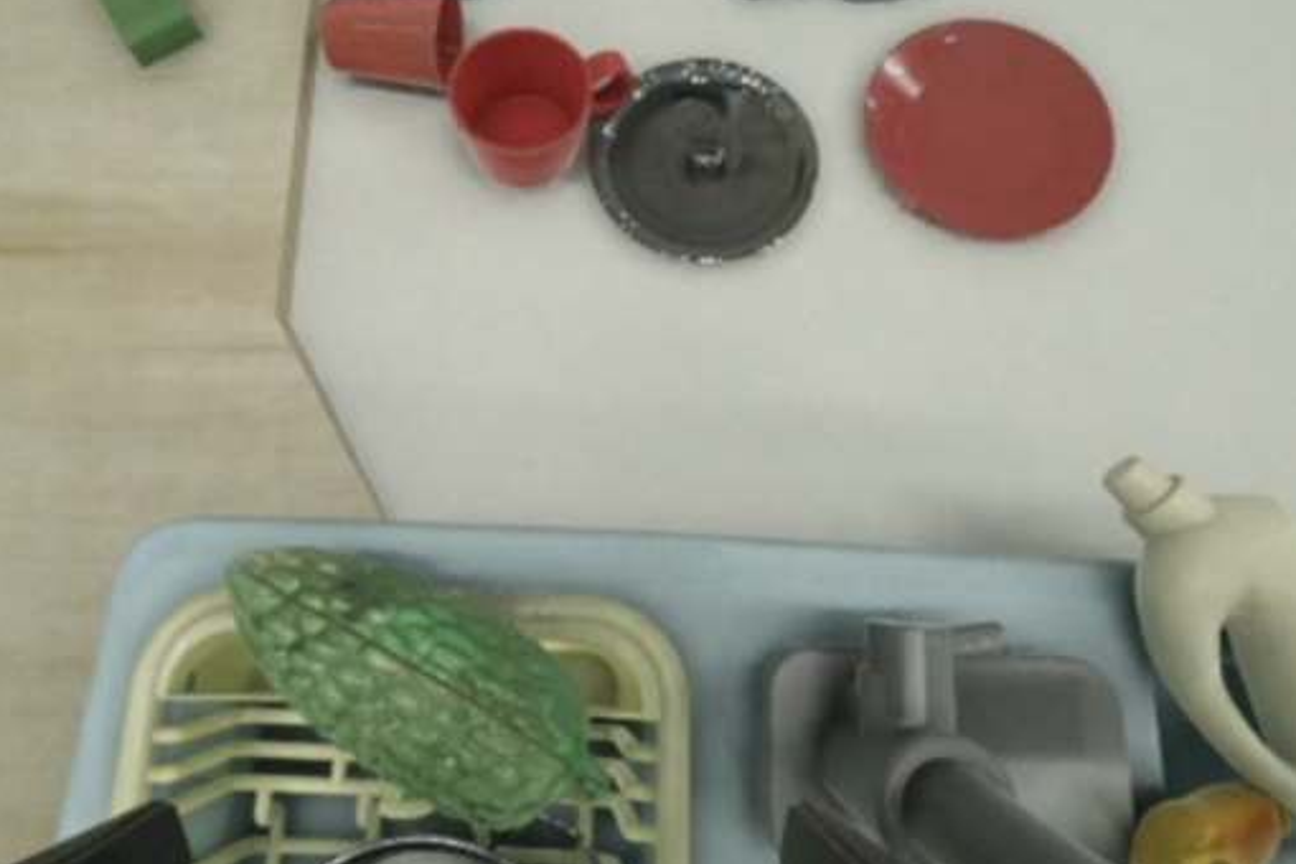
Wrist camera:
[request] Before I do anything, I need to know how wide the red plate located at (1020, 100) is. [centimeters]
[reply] 10.5 cm.
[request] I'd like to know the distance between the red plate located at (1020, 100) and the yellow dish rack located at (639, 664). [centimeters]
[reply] 30.8 cm.
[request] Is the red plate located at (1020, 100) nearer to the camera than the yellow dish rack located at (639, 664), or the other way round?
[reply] The yellow dish rack.
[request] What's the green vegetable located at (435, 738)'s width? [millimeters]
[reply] 42 mm.
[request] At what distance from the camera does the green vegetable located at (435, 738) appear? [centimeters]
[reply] 18.4 cm.
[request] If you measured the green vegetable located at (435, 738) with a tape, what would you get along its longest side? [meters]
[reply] 0.101 m.
